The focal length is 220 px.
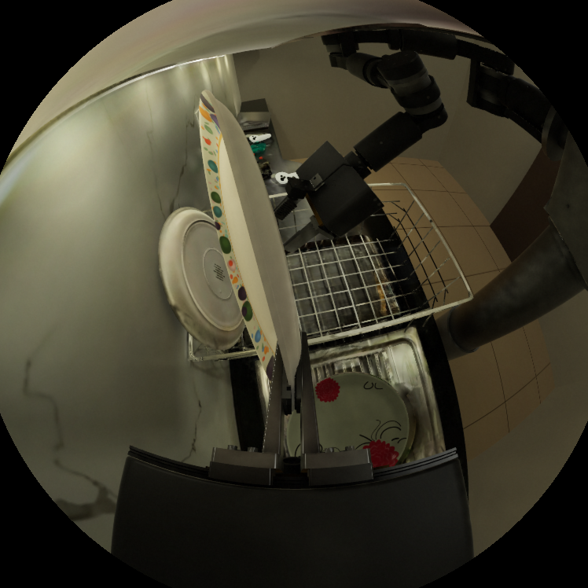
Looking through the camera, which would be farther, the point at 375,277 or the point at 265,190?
the point at 375,277

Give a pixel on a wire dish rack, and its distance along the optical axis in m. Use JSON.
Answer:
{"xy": [355, 332], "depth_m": 0.331}

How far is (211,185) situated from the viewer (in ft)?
0.872

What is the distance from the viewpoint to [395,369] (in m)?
0.517

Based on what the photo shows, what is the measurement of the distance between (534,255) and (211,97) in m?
0.564

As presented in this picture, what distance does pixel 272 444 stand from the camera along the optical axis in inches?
2.87

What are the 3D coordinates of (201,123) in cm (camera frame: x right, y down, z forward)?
(-9.3, -17.1, 15.9)

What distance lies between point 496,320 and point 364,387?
1.284 feet

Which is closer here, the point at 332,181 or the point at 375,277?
the point at 332,181

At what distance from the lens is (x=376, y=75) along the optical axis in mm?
198

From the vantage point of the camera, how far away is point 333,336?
330mm

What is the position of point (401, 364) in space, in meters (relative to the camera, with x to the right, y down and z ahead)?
(0.288, 0.189, 0.521)

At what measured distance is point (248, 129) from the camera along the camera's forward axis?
3.767 ft

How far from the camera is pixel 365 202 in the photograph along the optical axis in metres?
0.230

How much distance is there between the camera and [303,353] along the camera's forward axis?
10.7 cm

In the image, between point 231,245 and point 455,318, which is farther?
point 455,318

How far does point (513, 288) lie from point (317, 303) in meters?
0.515

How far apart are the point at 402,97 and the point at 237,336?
1.602 ft
